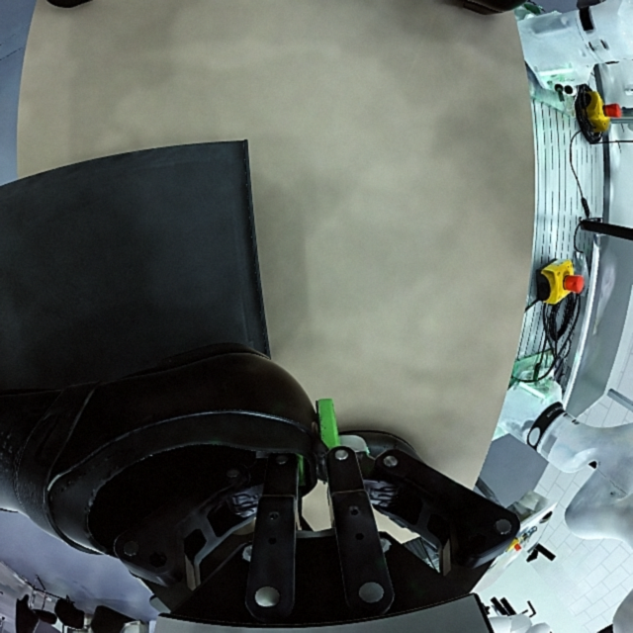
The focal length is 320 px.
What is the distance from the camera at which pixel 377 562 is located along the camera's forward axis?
0.064m

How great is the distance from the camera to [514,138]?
0.300 m

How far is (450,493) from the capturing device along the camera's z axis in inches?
3.43

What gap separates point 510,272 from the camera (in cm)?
36.3

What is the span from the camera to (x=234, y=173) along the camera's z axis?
0.619ft

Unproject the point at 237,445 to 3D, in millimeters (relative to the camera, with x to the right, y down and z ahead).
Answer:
(-28, 46, 103)

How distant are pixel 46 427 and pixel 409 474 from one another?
0.143 m

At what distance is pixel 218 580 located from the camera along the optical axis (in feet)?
0.213

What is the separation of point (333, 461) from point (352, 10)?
37.4 cm

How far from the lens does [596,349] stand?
26.22 inches

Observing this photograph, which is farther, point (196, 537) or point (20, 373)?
point (20, 373)

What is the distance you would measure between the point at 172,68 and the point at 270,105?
9.8 centimetres

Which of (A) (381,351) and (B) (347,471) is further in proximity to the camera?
(A) (381,351)

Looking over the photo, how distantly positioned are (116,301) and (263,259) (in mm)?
138

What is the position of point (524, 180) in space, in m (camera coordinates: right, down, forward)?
(0.272, -0.178, 0.324)

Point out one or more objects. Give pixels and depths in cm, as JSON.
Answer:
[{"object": "emergency stop button", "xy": [597, 117], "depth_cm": 42.1}]

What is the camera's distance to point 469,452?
0.473m

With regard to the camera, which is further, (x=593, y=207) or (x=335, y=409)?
(x=593, y=207)
